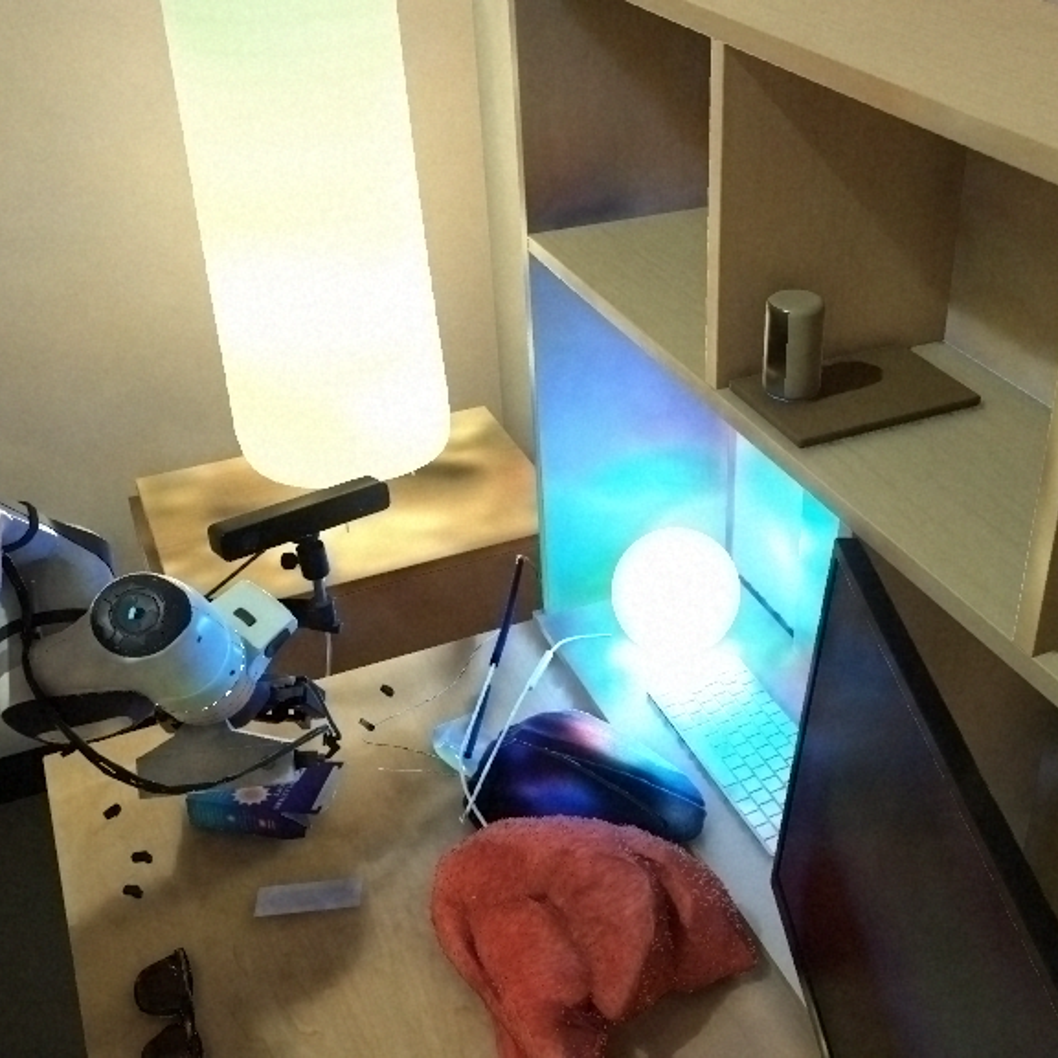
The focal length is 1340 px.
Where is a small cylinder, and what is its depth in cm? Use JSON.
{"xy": [798, 351], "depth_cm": 98.5}
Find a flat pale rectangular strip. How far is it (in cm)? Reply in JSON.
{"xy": [329, 895], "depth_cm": 123.6}
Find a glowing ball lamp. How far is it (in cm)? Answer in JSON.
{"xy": [676, 577], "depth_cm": 144.3}
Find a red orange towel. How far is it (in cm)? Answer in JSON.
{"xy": [572, 934], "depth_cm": 108.3}
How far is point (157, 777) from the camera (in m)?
1.15
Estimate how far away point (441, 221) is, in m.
2.23
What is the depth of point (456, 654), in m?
1.55
